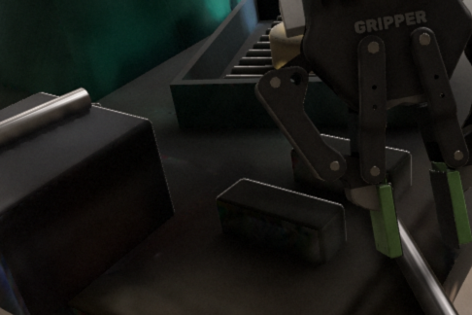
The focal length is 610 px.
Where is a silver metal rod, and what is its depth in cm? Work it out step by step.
Location: (413, 268)
Edges: (409, 285), (433, 271)
Size in pixels = sqrt((433 - 409)^2 + (285 - 271)^2) = 28 px
Real size ≈ 1.4 cm
Distance from the camera = focal length * real size / size in pixels = 610 * 1.4 / 28 = 30.5 cm
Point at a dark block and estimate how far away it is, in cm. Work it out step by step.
Location: (240, 217)
Edges: (215, 203), (346, 239)
Size in pixels = sqrt((346 - 215)^2 + (239 - 203)^2) = 136 px
Real size ≈ 8.1 cm
Distance from the camera = focal length * real size / size in pixels = 610 * 8.1 / 136 = 36.3 cm
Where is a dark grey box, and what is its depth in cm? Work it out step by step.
Location: (83, 225)
Edges: (31, 135), (97, 278)
Size in pixels = sqrt((97 - 31)^2 + (278 - 135)^2) = 157 px
Real size ≈ 9.3 cm
Distance from the camera = focal length * real size / size in pixels = 610 * 9.3 / 157 = 36.1 cm
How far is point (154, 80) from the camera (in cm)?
60.8
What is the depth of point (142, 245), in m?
0.379
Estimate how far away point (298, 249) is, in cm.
34.8
